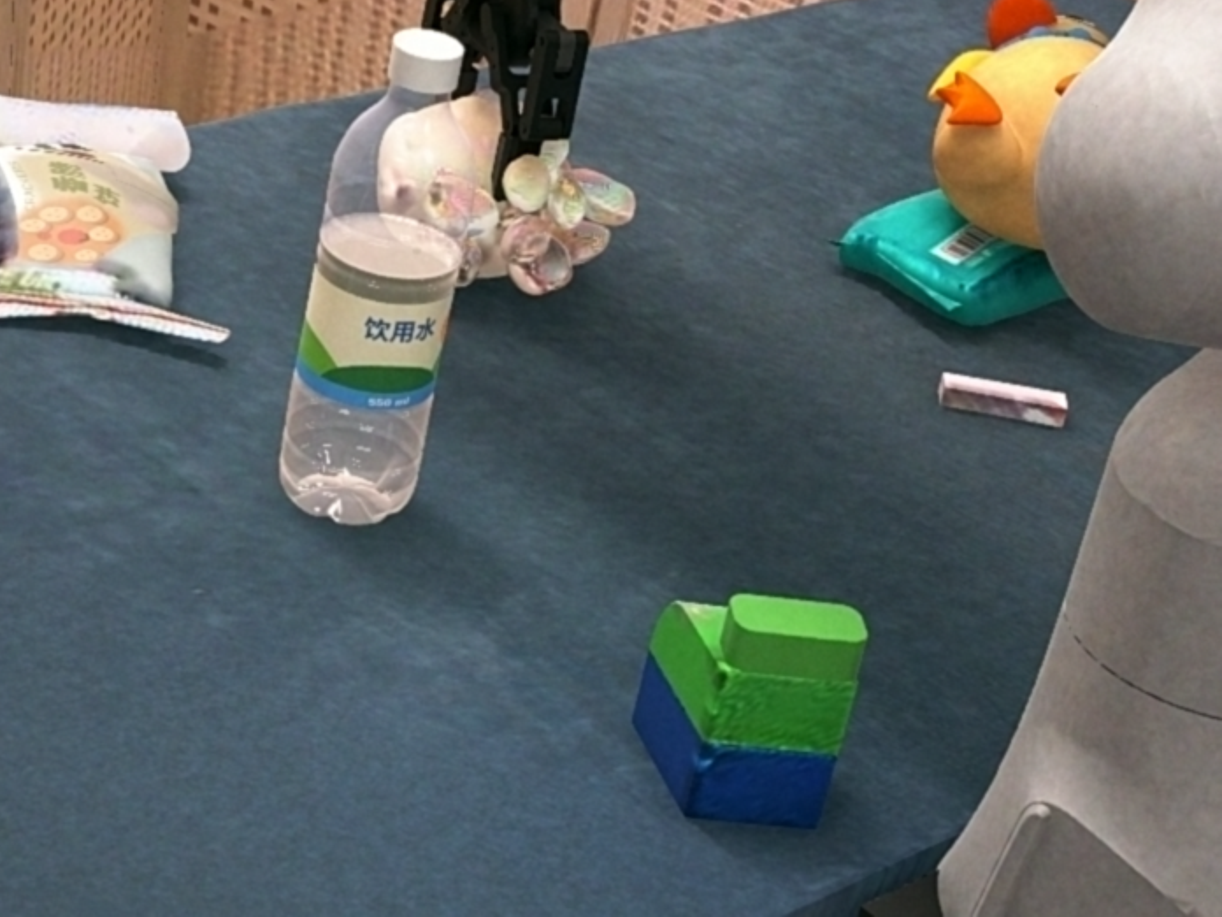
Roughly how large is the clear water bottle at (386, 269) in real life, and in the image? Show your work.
Actual size ≈ 20.3 cm
Endpoints: (339, 523), (420, 93)
Size in the image = √((420 − 339)² + (523 − 93)²) = 438 px
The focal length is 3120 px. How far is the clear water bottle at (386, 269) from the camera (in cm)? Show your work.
Distance = focal length × actual size ÷ size in the image = 3120 × 20.3 ÷ 438 = 144.6 cm
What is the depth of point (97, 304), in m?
1.533
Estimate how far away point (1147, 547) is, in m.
1.118
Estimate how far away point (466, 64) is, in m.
1.674
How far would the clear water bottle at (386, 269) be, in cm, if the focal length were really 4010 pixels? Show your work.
Distance = focal length × actual size ÷ size in the image = 4010 × 20.3 ÷ 438 = 185.9 cm
